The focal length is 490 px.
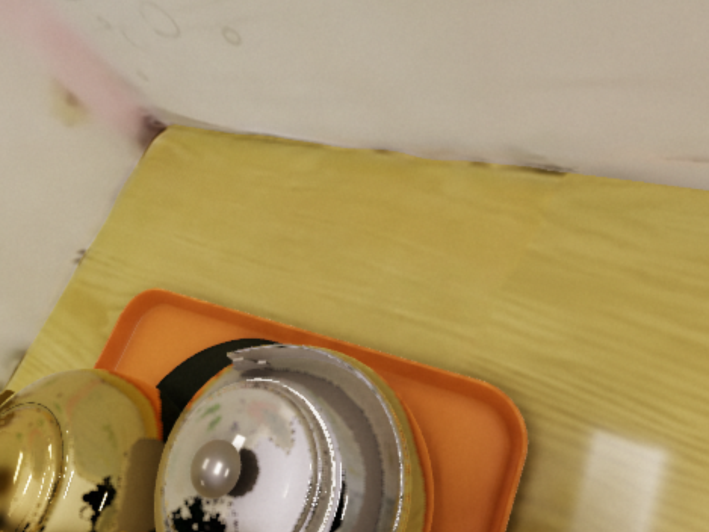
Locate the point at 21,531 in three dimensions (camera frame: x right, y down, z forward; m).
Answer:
(-0.152, 0.121, 0.202)

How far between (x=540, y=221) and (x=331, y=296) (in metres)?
0.13

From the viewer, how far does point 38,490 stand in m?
0.21

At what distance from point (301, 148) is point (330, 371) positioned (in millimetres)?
234

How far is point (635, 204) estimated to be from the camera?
277 millimetres

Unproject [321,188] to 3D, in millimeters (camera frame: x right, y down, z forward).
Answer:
(-28, -55, 367)

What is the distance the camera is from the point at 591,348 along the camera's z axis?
25.0 centimetres

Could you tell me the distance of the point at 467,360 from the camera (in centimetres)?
26.9

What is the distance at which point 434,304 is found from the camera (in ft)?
0.96

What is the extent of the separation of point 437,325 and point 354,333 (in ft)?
0.17

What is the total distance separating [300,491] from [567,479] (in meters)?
0.13

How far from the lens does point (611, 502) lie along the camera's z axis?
0.22m

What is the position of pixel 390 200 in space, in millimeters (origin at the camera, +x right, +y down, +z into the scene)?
(22, -42, 338)

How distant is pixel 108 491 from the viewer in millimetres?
213

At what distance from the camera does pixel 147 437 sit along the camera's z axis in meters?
0.24

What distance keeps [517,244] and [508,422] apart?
103 millimetres

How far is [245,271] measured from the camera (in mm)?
357
